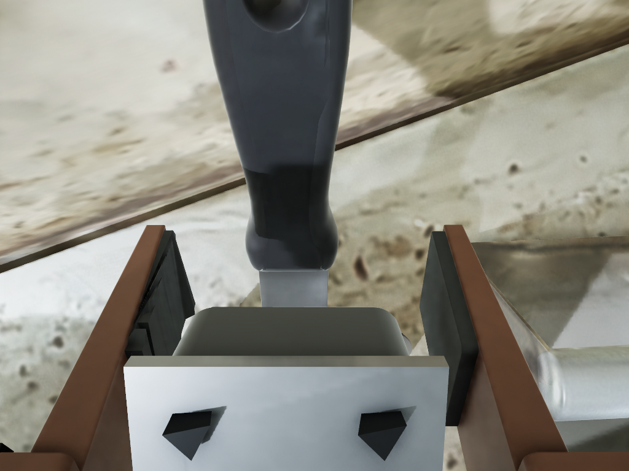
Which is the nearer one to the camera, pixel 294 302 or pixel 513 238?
pixel 294 302

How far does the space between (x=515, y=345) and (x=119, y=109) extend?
154 mm

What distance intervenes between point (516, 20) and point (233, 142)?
5.51 inches

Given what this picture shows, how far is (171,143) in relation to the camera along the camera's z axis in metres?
0.249

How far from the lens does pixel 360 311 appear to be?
0.063 metres

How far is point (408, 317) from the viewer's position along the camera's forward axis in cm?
32.5

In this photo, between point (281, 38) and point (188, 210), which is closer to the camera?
point (281, 38)

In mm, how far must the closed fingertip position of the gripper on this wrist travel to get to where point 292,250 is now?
42

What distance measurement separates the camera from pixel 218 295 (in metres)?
0.326

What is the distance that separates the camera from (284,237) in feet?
0.575

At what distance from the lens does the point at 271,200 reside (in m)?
0.162

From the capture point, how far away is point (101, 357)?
3.96 inches

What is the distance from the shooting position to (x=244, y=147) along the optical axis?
0.147 meters

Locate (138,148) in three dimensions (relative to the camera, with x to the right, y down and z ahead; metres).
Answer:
(-0.074, -0.037, 0.240)

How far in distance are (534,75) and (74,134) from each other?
0.916 feet

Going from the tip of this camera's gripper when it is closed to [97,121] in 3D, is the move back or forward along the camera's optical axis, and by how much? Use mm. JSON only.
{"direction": "forward", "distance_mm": 60}

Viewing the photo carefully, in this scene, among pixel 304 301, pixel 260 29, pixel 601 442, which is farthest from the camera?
pixel 601 442

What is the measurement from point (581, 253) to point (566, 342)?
0.051 meters

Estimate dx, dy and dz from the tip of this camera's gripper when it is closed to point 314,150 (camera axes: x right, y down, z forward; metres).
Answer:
(0.002, -0.030, 0.008)

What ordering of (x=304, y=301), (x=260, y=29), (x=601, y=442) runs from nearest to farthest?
(x=260, y=29) < (x=304, y=301) < (x=601, y=442)

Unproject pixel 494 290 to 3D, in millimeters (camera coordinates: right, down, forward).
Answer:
(86, 26, 272)

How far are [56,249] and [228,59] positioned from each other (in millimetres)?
278

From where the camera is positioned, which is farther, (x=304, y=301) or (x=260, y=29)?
(x=304, y=301)

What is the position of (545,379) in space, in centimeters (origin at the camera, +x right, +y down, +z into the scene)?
(9.0, 5.6, 22.2)

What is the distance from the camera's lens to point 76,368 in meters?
0.099

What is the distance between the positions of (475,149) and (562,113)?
0.057m

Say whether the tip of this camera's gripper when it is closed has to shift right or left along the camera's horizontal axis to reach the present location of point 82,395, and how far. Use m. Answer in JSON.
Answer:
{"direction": "left", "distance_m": 0.036}
